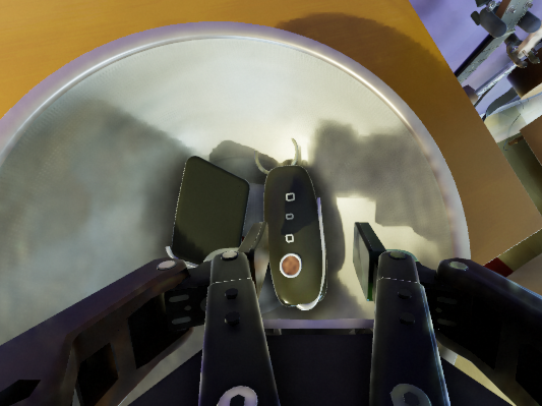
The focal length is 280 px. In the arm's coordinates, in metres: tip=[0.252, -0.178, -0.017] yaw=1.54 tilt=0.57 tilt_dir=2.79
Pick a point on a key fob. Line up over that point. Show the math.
Key fob: at (287, 262)
Spot straight below the gripper: (303, 244)
Gap right in the picture ≈ -0.010 m
Gap up in the picture ≈ -0.010 m
Picture right, in the arm's axes = (cos(yaw), sin(yaw)) = (cos(1.54), sin(1.54)) = (0.031, 1.000)
Picture up, in the arm's axes = (-sin(yaw), cos(yaw)) = (-1.000, 0.031)
Move = gap right × picture right + gap up × picture up = -0.010 × (0.031, 1.000) + (-0.010) × (-1.000, 0.031) = (0.010, -0.010) m
Target = tip + move = (0.252, -0.178) + (0.010, -0.010) = (0.262, -0.188) m
Distance to move = √(0.010² + (-0.010)²) = 0.014 m
Lined up to begin with (within 0.02 m)? 0.014 < 0.02, so yes
